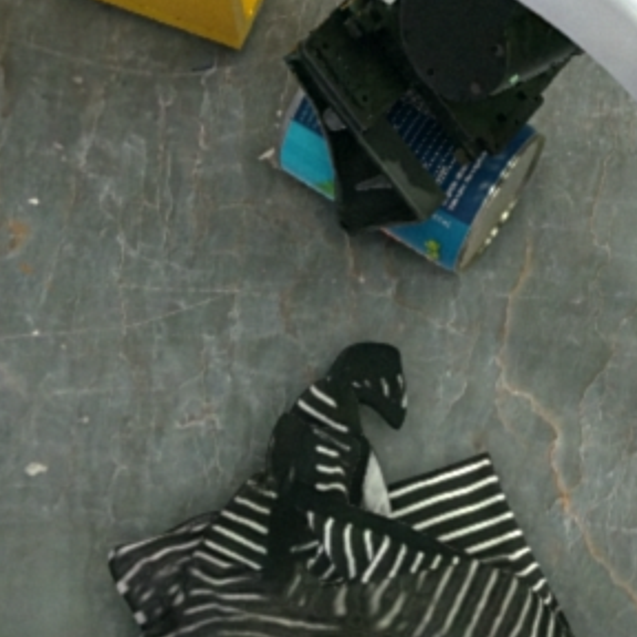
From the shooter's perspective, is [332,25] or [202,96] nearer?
[332,25]

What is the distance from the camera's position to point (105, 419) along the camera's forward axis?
89.7 centimetres

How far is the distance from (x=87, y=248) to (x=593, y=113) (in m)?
0.28

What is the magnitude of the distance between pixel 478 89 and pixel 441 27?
0.03 meters

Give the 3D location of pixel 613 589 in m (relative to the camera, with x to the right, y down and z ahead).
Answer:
(0.147, 0.134, 0.862)

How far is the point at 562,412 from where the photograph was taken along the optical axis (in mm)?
889

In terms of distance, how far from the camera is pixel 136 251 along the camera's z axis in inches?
36.32

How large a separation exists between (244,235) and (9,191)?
0.13m

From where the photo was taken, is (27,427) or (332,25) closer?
(332,25)

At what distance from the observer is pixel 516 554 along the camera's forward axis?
0.86 meters

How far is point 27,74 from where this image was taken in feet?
3.13

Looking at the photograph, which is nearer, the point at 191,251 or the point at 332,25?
the point at 332,25

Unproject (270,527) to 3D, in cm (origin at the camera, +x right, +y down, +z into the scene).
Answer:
(-2.3, 10.1, 84.4)

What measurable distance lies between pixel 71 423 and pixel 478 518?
0.21 metres

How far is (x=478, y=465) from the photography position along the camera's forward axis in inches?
34.35

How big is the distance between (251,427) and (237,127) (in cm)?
16.8

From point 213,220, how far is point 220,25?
0.11 metres

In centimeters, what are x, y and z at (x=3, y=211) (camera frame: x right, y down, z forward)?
(-16.9, -5.8, 93.2)

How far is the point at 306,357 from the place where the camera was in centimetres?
90.2

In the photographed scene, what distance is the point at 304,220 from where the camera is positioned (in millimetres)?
924

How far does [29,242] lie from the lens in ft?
3.04
